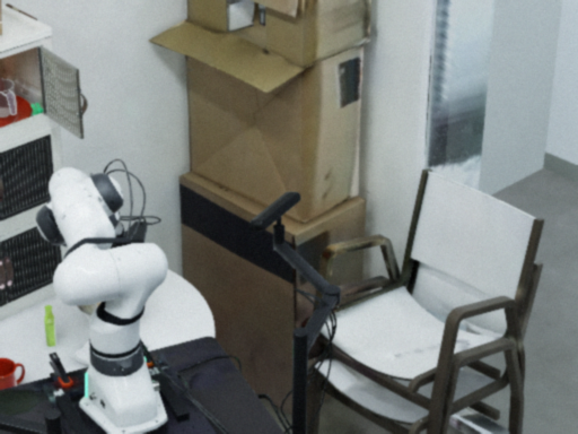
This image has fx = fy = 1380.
Which is nearest the camera out of the chair located at <462, 382> and the clamp located at <57, 365>?
clamp
Next, the distance between the clamp located at <57, 365> and the spot at <129, 415>. Answer in meters. No need to be exact. Digits only.
0.3
Camera-wise, the spot at <111, 346> or the spot at <312, 29>, which is closer?
spot at <111, 346>
Is the gap between the camera and the spot at <129, 415> smaller than 1.4 m? Return a boolean.
false
What's the camera depth reading for the spot at <72, 232>? Answer in meters. No need to be exact. Digits only.
3.1
